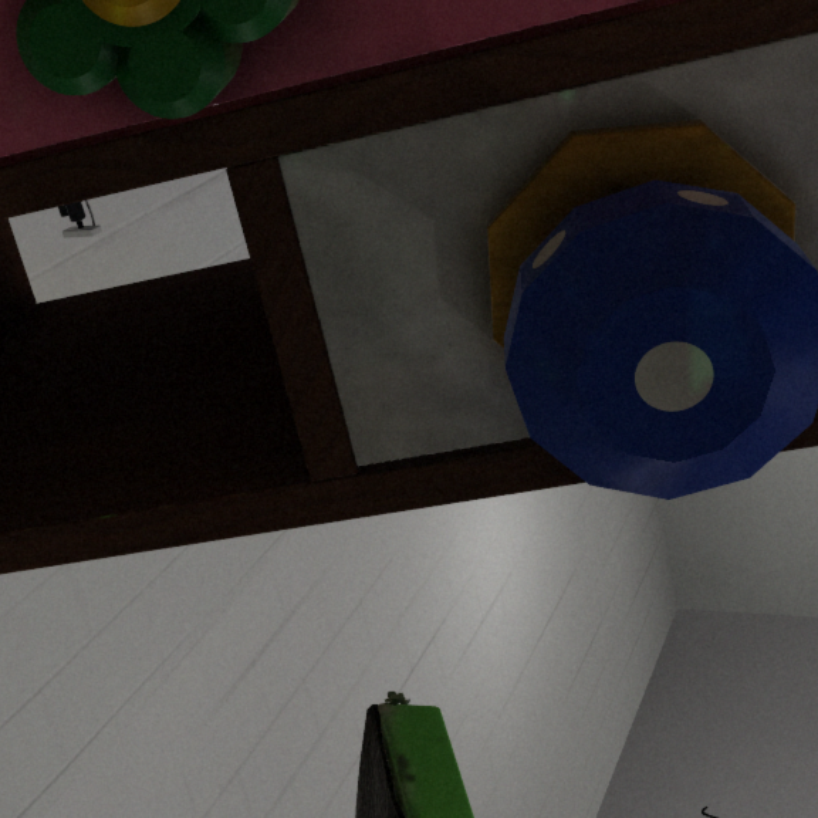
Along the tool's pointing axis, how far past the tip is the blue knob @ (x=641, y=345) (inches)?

Approximately 0.6 inches.

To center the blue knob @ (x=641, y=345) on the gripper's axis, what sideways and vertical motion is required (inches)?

Go 2.4 inches to the right and 1.7 inches up.

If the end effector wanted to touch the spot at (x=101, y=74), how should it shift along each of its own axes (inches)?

0.1 inches to the left, 2.8 inches up and 1.6 inches forward, relative to the hand.

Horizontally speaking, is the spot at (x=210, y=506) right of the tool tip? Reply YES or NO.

YES

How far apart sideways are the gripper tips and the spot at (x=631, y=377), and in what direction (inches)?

Should be 2.4 inches to the right.

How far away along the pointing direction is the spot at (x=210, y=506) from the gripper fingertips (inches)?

2.7 inches in the pointing direction.

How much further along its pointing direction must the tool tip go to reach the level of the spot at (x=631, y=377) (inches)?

Approx. 0.6 inches.

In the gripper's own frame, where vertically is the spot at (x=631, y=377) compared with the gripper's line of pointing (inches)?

Jog 1.5 inches up.

